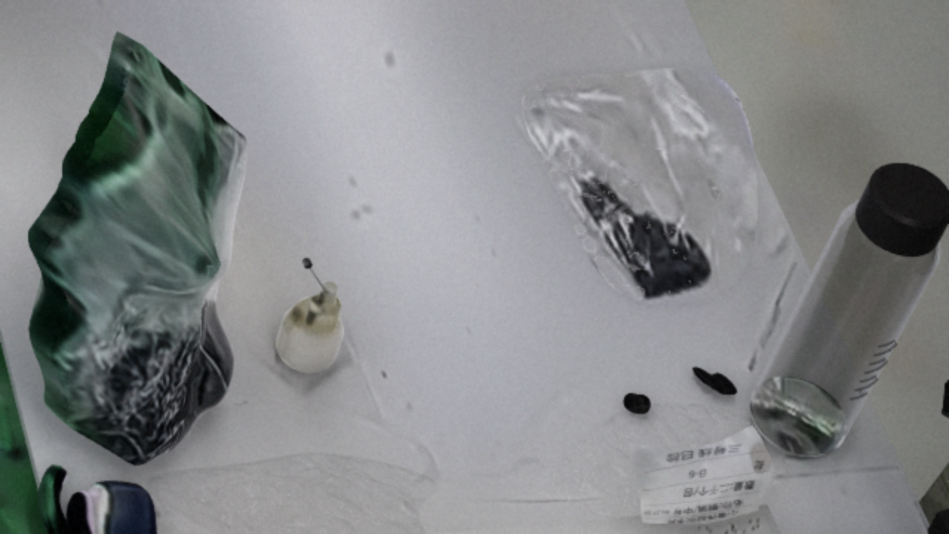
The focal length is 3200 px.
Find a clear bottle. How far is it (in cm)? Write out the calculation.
Pixel: (822, 335)
Edges: (793, 309), (887, 358)
Apparent size = √((887 - 793)² + (358 - 309)²) = 106 px
Actual size ≈ 7.1 cm
Distance = focal length × actual size / apparent size = 3200 × 7.1 / 106 = 214.3 cm
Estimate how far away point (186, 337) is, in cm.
202.1
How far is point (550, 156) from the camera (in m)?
2.339
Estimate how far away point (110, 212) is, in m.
2.037
